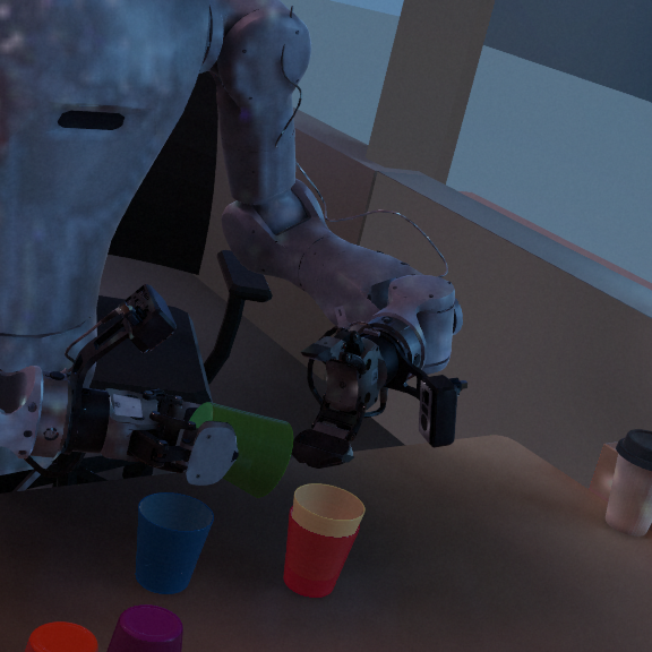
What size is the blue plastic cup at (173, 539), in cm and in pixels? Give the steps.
True span: about 10.3 cm
Opposite edges: (171, 594), (176, 493)
Apparent span = sqrt((176 - 171)^2 + (594 - 493)^2) = 101 px
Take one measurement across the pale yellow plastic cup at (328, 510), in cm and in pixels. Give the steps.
True span: about 7.5 cm
Opposite edges: (293, 499), (360, 521)
Apparent span = sqrt((360 - 293)^2 + (521 - 499)^2) = 71 px
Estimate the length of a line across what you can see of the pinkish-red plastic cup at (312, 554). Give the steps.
True span: about 6.4 cm
Opposite edges: (286, 548), (344, 563)
Apparent span = sqrt((344 - 286)^2 + (563 - 548)^2) = 60 px
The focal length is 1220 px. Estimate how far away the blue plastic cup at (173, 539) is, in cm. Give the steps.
Depth = focal length * true span / apparent span = 1220 * 10.3 / 101 = 124.4 cm
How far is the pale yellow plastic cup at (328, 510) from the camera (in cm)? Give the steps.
Depth = focal length * true span / apparent span = 1220 * 7.5 / 71 = 128.9 cm
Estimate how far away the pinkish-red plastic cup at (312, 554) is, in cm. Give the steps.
Depth = focal length * true span / apparent span = 1220 * 6.4 / 60 = 130.1 cm
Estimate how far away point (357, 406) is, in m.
1.265
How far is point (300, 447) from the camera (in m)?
1.250
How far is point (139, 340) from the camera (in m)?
1.054
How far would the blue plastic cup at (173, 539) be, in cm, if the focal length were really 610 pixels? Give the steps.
Depth = focal length * true span / apparent span = 610 * 10.3 / 101 = 62.2 cm
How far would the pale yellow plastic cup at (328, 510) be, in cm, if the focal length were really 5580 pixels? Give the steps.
Depth = focal length * true span / apparent span = 5580 * 7.5 / 71 = 589.4 cm
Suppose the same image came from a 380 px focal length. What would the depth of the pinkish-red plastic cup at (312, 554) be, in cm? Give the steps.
Depth = focal length * true span / apparent span = 380 * 6.4 / 60 = 40.5 cm
